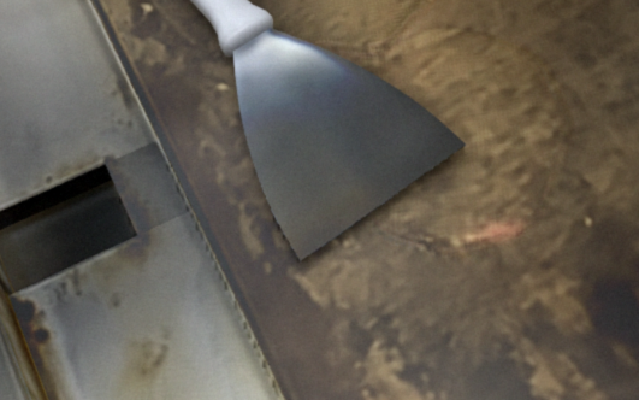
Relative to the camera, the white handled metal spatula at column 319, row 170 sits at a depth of 523 mm.
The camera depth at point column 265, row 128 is 533 mm.
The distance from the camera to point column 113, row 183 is 583 mm.
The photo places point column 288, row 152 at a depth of 527 mm.
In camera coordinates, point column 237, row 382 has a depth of 511 mm.
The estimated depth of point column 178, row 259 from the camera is 540 mm.
